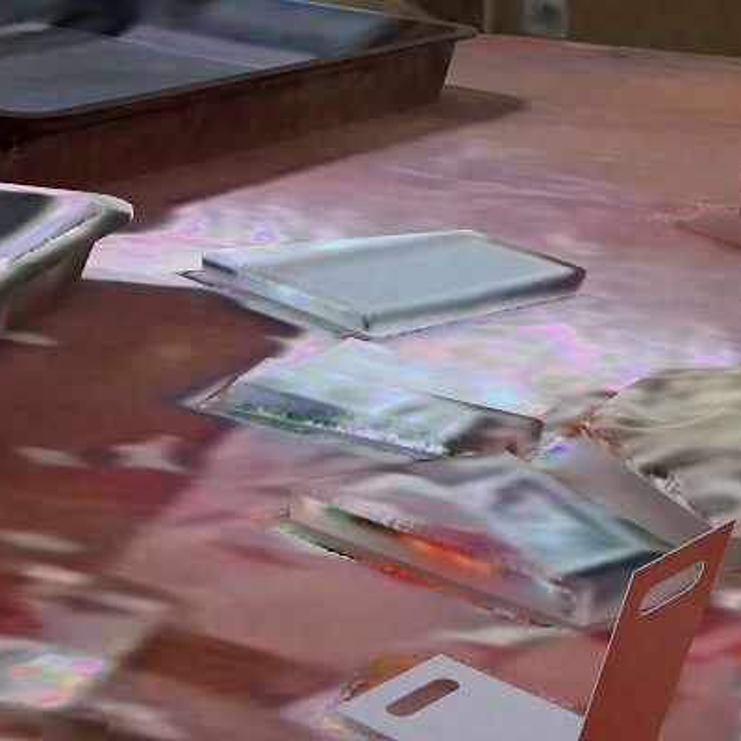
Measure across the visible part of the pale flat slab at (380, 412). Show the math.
Real size ≈ 11.3 cm
Edge pixels: (235, 380), (531, 446)
Size in pixels = √((531 − 235)² + (446 − 380)²) = 303 px
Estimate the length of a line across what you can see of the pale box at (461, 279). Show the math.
Real size ≈ 14.3 cm
Edge pixels: (261, 295), (585, 270)
Size in pixels = √((585 − 261)² + (295 − 270)²) = 325 px
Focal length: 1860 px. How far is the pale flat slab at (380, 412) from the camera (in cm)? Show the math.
Distance = focal length × real size / size in pixels = 1860 × 11.3 / 303 = 69.4 cm
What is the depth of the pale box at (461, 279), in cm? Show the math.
Distance = focal length × real size / size in pixels = 1860 × 14.3 / 325 = 81.8 cm
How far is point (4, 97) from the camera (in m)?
1.140
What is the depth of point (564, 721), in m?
0.471
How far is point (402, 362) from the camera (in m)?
0.723
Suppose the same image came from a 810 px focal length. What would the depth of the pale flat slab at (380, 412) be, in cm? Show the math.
Distance = focal length × real size / size in pixels = 810 × 11.3 / 303 = 30.2 cm
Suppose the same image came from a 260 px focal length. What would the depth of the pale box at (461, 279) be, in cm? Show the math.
Distance = focal length × real size / size in pixels = 260 × 14.3 / 325 = 11.4 cm
